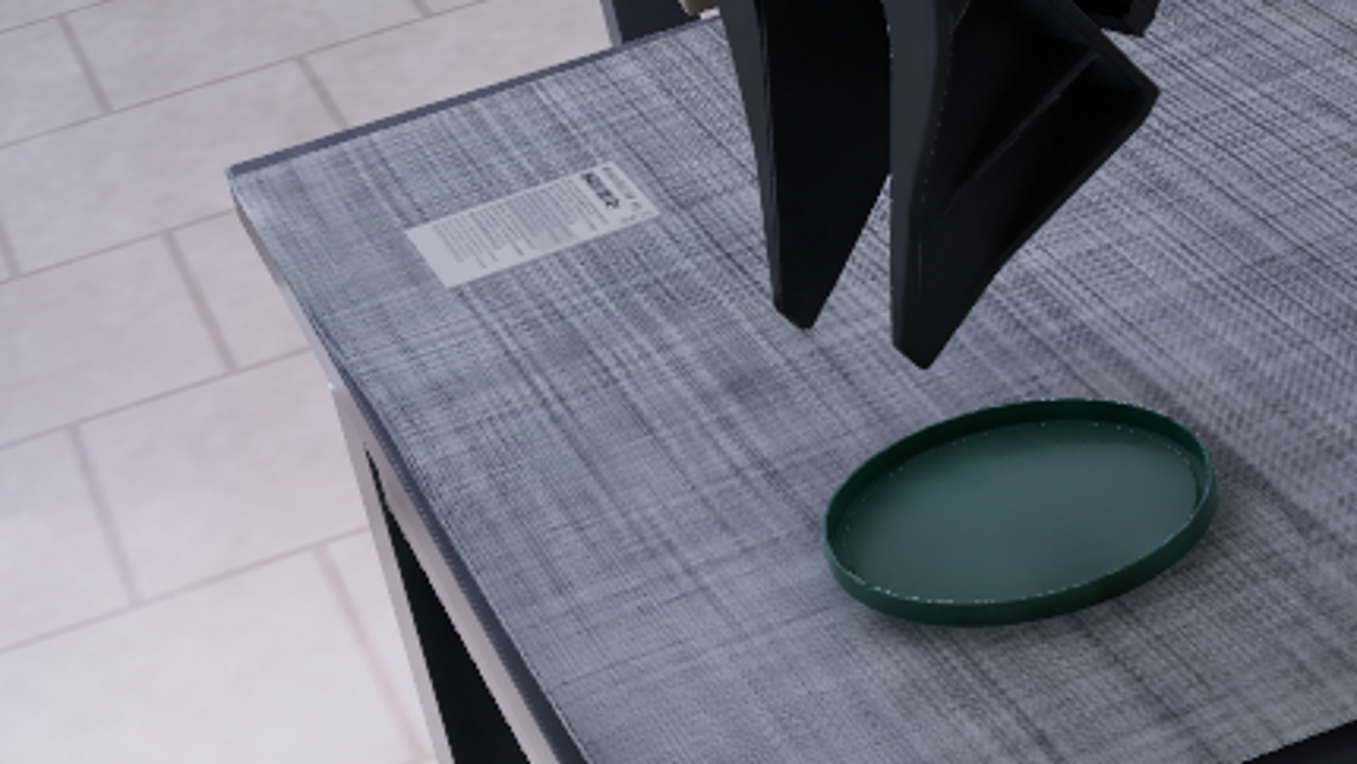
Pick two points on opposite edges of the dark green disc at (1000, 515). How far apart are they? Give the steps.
Real span: about 8.8 cm
Edge pixels: (824, 551), (1214, 473)
Span in pixels = sqrt((1214 - 824)^2 + (551 - 473)^2) = 398 px
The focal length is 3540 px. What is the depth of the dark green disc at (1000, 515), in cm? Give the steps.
Distance from the camera = focal length * real span / span in pixels = 3540 * 8.8 / 398 = 78.3 cm
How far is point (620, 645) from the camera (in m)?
0.76
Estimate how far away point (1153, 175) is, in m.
0.92
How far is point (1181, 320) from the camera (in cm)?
84.9
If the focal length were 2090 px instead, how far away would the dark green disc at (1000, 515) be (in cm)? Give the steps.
Distance from the camera = focal length * real span / span in pixels = 2090 * 8.8 / 398 = 46.2 cm
